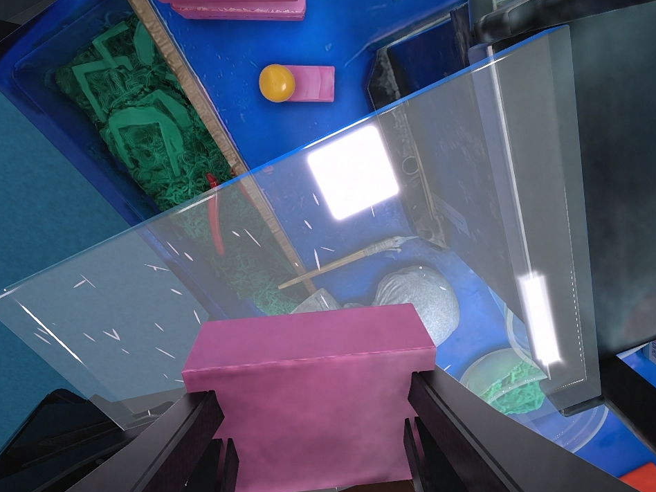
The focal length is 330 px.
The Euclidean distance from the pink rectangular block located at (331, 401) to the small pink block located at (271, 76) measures 7.1 inches.
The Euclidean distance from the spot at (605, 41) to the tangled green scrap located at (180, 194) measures 13.5 inches.
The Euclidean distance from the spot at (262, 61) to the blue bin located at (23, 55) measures 7.6 inches.
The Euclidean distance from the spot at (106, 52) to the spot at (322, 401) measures 13.5 inches.
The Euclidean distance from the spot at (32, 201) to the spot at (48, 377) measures 27.6 inches.
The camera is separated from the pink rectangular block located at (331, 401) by 3.1 inches.
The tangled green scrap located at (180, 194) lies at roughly 13.5 inches from the camera.
